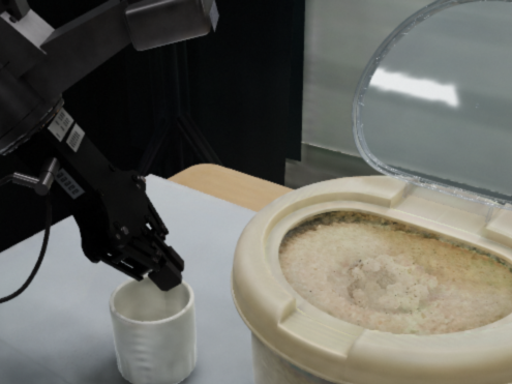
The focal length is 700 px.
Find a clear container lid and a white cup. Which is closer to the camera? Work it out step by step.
Clear container lid: pixel (459, 157), depth ≈ 45.0 cm
White cup: pixel (164, 324), depth ≈ 49.6 cm
Compare the depths: 45.0 < 49.6
Closer: clear container lid
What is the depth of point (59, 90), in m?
0.424
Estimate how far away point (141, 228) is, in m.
0.473
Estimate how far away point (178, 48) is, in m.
1.670
